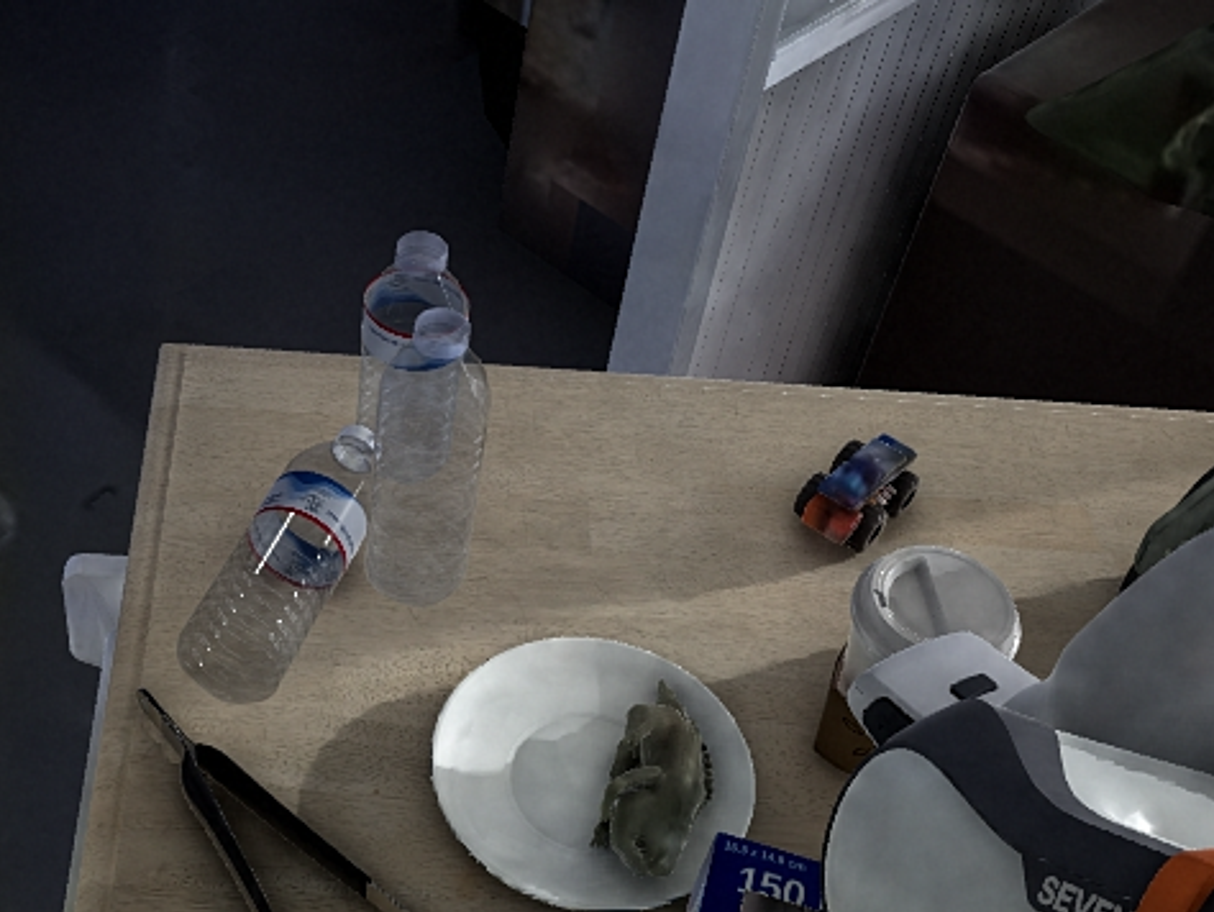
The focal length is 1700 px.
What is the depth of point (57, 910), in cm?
189.2
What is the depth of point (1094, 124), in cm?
154.5
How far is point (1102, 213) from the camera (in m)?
1.657
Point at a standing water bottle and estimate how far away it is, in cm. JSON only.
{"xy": [426, 564], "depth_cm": 99.2}
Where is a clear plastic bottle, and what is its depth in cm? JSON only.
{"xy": [254, 577], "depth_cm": 94.9}
